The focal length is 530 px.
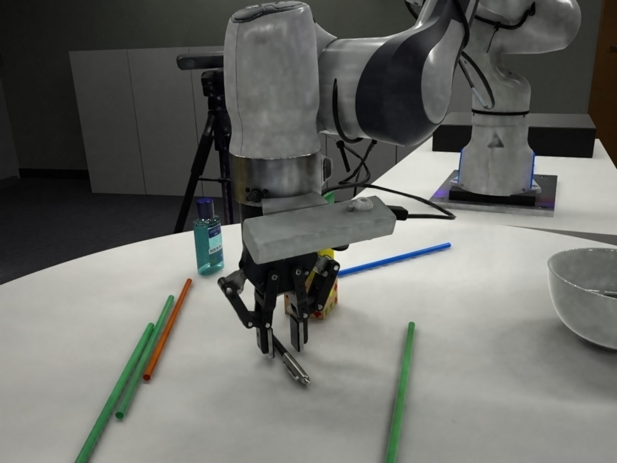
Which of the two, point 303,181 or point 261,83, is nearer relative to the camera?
point 261,83

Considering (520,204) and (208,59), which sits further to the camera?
(208,59)

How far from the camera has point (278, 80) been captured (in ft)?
1.480

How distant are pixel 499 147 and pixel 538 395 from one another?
0.666 metres

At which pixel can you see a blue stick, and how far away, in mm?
(431, 249), 869 mm

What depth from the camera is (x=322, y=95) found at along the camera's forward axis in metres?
0.509

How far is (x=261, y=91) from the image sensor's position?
0.454m

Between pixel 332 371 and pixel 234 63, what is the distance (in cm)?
32.2

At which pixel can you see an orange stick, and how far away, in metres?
[170, 323], 0.651 metres

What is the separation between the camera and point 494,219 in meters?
1.037

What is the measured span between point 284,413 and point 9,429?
25.3cm

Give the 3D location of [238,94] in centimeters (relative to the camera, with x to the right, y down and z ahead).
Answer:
(-6.1, -12.0, 46.3)

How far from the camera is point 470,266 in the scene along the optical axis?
2.667ft

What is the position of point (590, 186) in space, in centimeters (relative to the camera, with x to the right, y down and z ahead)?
(66.7, -10.6, 125.2)

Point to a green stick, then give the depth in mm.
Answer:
[393, 440], 445 mm

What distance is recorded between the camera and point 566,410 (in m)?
0.487

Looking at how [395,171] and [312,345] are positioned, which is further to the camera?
[395,171]

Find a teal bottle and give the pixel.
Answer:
(213,257)

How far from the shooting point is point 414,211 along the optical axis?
1.102 m

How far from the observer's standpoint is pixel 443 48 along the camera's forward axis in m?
0.486

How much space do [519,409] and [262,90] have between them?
1.221 ft
